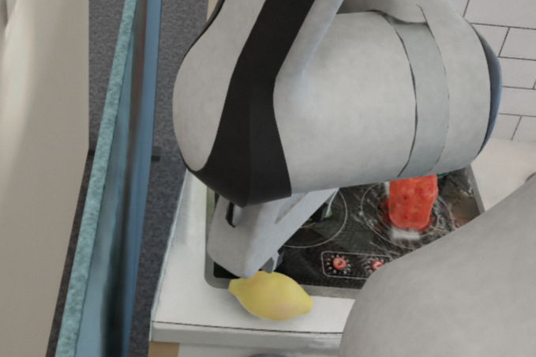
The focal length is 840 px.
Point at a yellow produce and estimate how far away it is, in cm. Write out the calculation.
Pixel: (271, 297)
Edges: (228, 285), (311, 306)
Apparent size = √((311 − 228)² + (306 − 285)²) = 86 px
True size ≈ 7.1 cm
Distance from the camera = focal length × true size ÷ apparent size = 840 × 7.1 ÷ 86 = 69.3 cm
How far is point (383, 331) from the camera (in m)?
0.27
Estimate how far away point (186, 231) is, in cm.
77.7
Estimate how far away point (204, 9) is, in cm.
223.2
